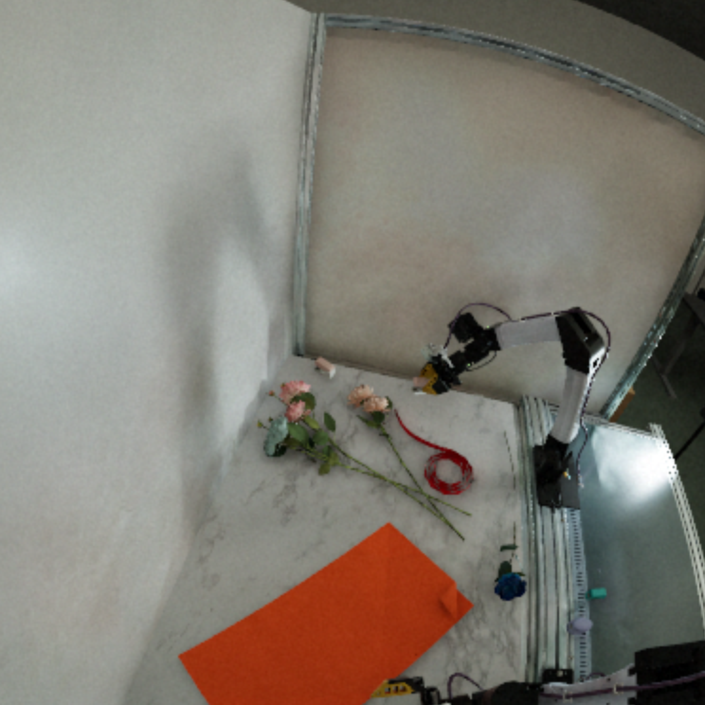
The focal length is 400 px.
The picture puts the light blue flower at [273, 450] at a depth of 915 mm.
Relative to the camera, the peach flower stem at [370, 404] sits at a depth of 1024 mm.
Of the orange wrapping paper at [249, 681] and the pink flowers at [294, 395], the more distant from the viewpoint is the pink flowers.
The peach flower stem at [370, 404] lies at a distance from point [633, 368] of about 810 mm.
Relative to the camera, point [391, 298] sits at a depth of 1112 mm.
